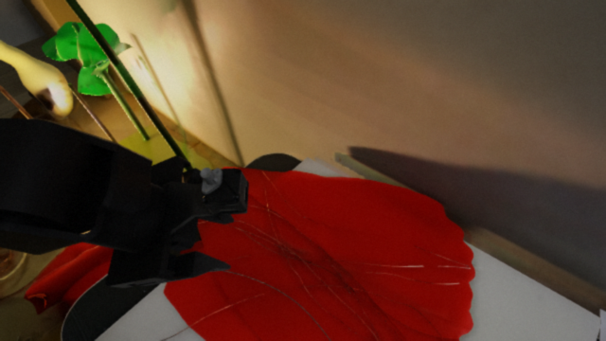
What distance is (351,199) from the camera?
457mm

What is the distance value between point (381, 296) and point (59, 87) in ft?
4.072

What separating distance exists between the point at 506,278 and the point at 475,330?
0.075 metres

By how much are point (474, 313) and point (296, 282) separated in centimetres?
20.0

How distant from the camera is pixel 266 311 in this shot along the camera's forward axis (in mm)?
367

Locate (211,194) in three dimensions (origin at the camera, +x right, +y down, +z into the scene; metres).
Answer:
(-0.061, 0.016, 0.211)

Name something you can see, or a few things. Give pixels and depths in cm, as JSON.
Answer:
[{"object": "pale yellow vase", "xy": [43, 74], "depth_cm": 104.3}, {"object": "red petal", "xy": [353, 217], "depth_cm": 43.6}]

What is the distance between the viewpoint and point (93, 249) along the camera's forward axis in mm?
665

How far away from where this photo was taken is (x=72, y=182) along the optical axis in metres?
0.198

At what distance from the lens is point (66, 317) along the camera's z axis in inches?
15.70

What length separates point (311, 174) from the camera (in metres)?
0.497

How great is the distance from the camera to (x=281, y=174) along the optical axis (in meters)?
0.503

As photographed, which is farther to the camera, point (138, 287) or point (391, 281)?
point (138, 287)

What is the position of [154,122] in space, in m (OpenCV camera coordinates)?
(-0.349, -0.112, 0.745)

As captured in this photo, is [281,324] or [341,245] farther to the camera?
[341,245]

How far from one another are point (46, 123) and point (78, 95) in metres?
0.645

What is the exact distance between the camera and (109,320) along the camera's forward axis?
15.37 inches

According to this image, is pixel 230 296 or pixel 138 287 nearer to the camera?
pixel 230 296
